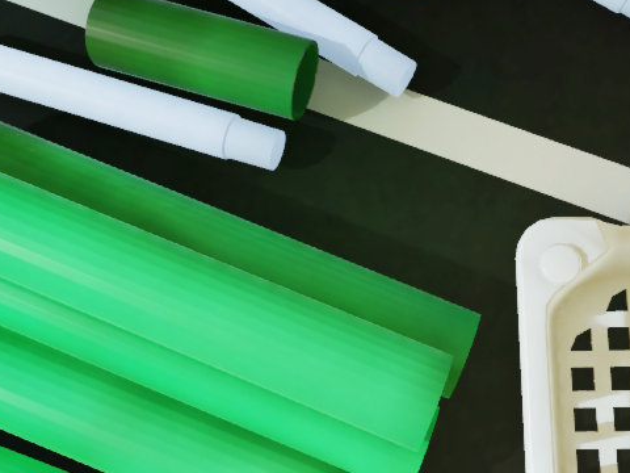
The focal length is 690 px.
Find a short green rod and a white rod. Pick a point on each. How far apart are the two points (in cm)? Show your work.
Short green rod: pixel (265, 78), depth ≈ 24.2 cm
White rod: pixel (131, 108), depth ≈ 25.3 cm
Gap across the image ≈ 5.2 cm
Depth gap = 25.3 − 24.2 = 1.1 cm
Distance = √(gap across the image² + depth gap²) = √(5.2² + 1.1²) = 5.3 cm
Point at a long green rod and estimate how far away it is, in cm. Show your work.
Position in the image: (251, 313)
Edge pixels: (184, 354), (223, 262)
Span in pixels = √((223 − 184)² + (354 − 262)²) = 100 px
Actual span ≈ 2.9 cm
Depth = focal length × actual span / span in pixels = 690 × 2.9 / 100 = 20.0 cm
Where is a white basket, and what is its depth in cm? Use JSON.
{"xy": [571, 267], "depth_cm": 21.4}
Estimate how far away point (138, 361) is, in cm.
22.2
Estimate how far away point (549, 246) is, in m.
0.216
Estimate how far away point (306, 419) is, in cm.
21.7
